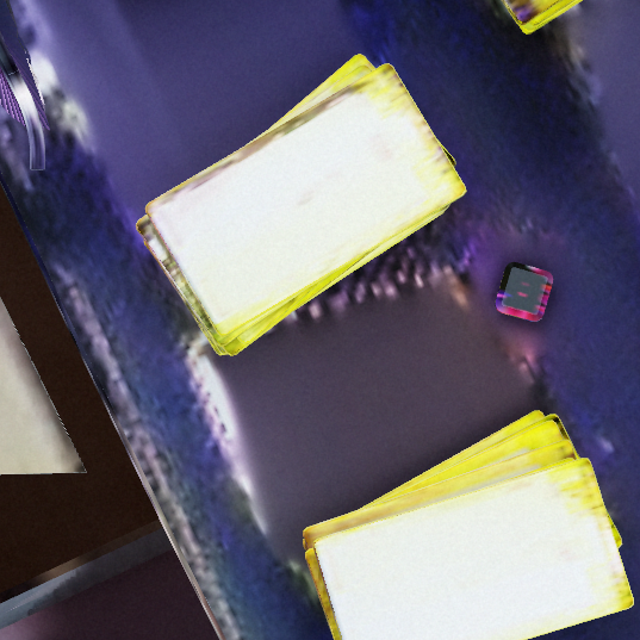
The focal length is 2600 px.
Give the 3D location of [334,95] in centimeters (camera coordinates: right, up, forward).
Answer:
(0.6, 8.7, 100.8)

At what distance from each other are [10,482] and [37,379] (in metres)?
0.594

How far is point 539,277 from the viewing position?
3.491 ft

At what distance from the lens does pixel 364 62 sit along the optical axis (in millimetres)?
1033

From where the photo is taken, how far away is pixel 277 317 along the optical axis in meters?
1.027

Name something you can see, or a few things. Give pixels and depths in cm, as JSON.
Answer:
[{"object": "small rounded square", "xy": [516, 300], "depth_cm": 106.3}]

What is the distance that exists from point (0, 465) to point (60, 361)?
59.3 centimetres

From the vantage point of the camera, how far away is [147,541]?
1462 millimetres

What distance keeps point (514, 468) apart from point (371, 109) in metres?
0.152

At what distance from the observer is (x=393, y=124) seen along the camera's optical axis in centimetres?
100.7

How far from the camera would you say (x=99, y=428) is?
1827mm

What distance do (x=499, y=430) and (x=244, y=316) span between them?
125mm

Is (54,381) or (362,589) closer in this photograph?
(362,589)

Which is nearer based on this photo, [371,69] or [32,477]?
[371,69]

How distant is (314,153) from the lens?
39.62 inches

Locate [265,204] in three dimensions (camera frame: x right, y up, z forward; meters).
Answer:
(-0.021, 0.045, 1.005)

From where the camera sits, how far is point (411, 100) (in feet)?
3.308

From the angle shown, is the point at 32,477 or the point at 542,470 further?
the point at 32,477
